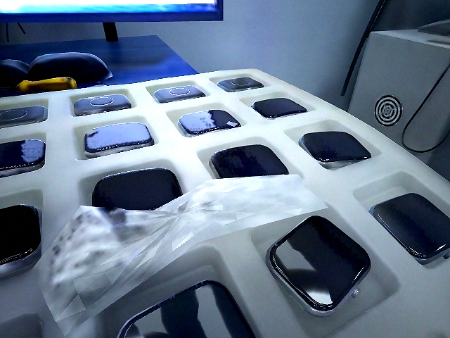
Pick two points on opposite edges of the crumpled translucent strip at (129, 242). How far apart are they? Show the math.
True span ≈ 12.4 cm
Edges: (39, 287), (268, 175)
Span in pixels = √((268 - 39)² + (287 - 175)²) = 255 px
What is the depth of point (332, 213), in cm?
16.2
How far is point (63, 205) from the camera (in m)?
0.14
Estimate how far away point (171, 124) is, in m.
0.22
